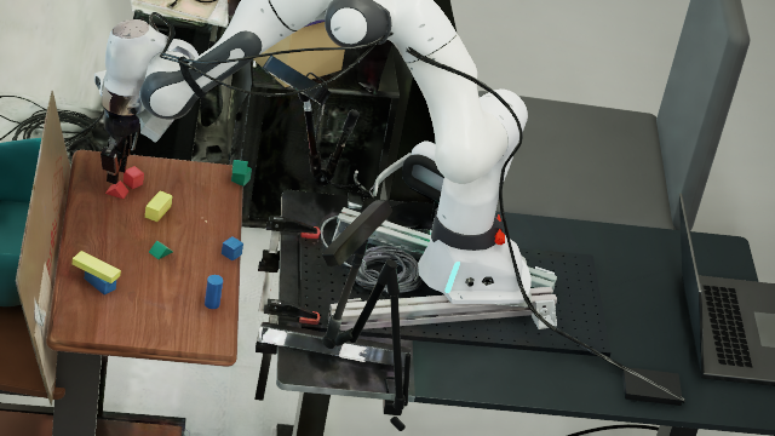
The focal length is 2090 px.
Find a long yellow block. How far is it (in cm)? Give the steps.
Location: (95, 268)
Edge pixels: (75, 256), (117, 277)
Apparent size = √((117 − 75)² + (277 − 256)²) = 47 px
Physical size ≈ 9.3 cm
Depth = focal length × physical size / apparent size = 2090 × 9.3 / 47 = 413.6 cm
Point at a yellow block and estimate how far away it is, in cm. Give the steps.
Location: (164, 199)
Edge pixels: (148, 217), (169, 193)
Apparent size = √((169 − 148)² + (217 − 193)²) = 32 px
Physical size ≈ 6.7 cm
Depth = focal length × physical size / apparent size = 2090 × 6.7 / 32 = 437.6 cm
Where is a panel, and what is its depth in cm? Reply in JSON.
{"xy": [41, 211], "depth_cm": 396.4}
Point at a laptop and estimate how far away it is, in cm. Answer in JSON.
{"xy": [736, 354], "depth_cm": 413.0}
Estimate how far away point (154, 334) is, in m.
3.874
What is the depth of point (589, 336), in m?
4.113
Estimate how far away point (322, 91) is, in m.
4.146
